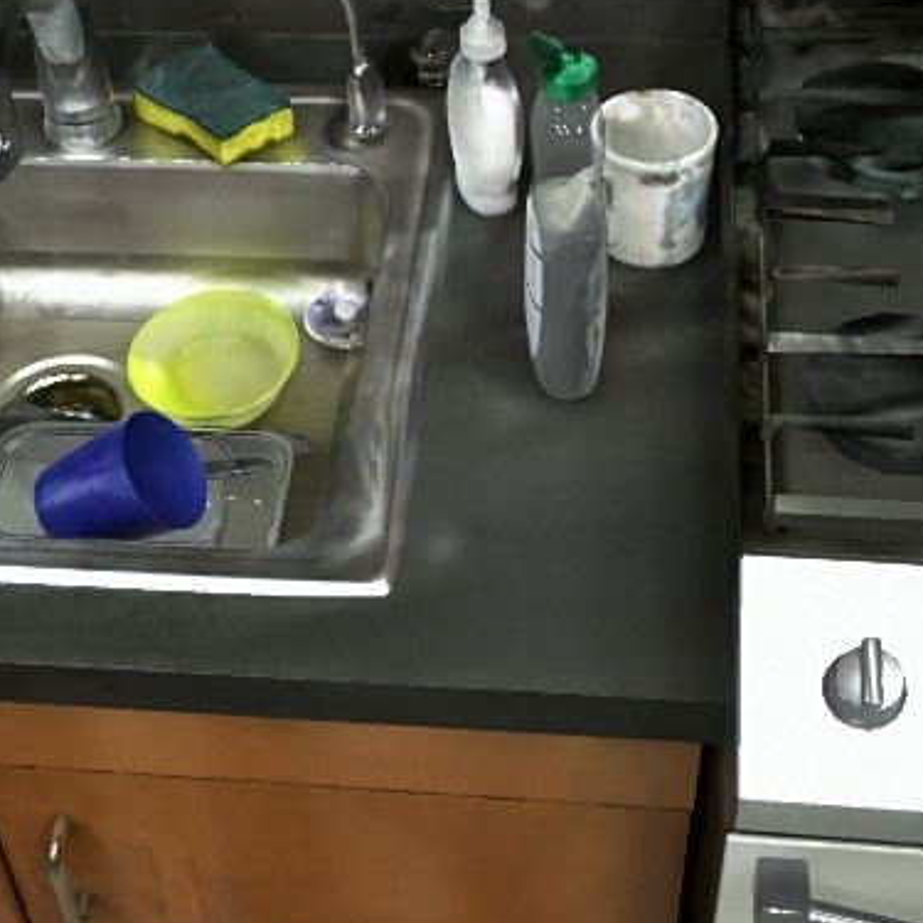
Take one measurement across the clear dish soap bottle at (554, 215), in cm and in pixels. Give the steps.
True span ~ 4.5 cm
Edge pixels: (526, 215), (604, 215)
Span in pixels = 604 - 526 = 78 px
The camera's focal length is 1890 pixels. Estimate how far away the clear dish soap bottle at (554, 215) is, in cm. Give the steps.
Depth = focal length * true span / span in pixels = 1890 * 4.5 / 78 = 109.0 cm
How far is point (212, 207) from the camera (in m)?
1.390
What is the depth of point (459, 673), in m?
1.042
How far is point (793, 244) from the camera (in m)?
1.166
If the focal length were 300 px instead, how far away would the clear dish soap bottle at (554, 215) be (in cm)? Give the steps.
Depth = focal length * true span / span in pixels = 300 * 4.5 / 78 = 17.3 cm
